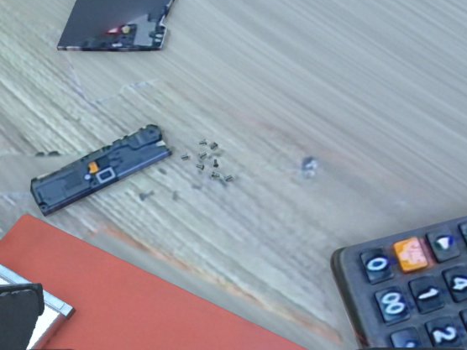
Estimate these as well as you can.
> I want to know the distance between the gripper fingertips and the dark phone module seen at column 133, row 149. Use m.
0.240 m.
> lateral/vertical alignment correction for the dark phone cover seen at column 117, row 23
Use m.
0.107 m left, then 0.020 m up.
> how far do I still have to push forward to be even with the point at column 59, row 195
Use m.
0.203 m.
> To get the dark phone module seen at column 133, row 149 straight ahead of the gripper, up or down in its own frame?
Down.
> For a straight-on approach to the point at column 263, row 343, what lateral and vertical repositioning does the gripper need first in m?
0.014 m left, then 0.077 m down.
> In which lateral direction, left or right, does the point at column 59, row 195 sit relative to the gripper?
Left.
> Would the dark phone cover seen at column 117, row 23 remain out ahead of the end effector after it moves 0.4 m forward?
No.
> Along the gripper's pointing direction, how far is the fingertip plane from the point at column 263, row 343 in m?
0.115 m.
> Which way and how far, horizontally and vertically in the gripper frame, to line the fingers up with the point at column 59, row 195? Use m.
0.115 m left, then 0.051 m down.
